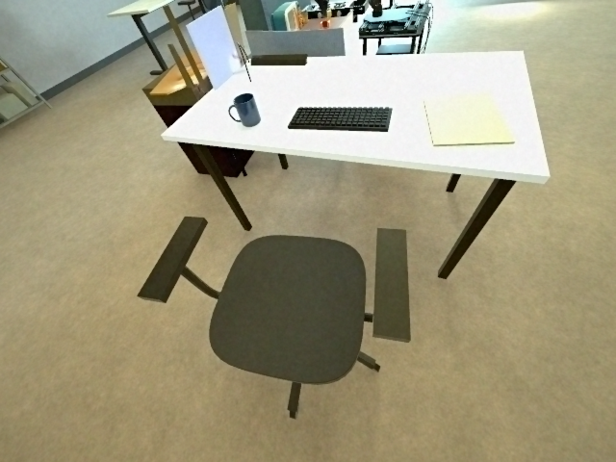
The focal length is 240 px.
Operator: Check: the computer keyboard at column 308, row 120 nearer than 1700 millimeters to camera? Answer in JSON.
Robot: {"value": true}
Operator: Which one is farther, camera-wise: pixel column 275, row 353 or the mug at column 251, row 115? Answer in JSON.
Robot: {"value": "mug at column 251, row 115"}
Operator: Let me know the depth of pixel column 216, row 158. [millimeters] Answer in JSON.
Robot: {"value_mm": 1819}
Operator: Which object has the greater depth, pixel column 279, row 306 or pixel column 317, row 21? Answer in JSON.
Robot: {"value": "pixel column 317, row 21"}
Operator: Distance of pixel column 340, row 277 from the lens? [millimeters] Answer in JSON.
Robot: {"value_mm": 790}
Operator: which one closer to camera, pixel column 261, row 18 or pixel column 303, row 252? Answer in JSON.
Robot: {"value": "pixel column 303, row 252"}
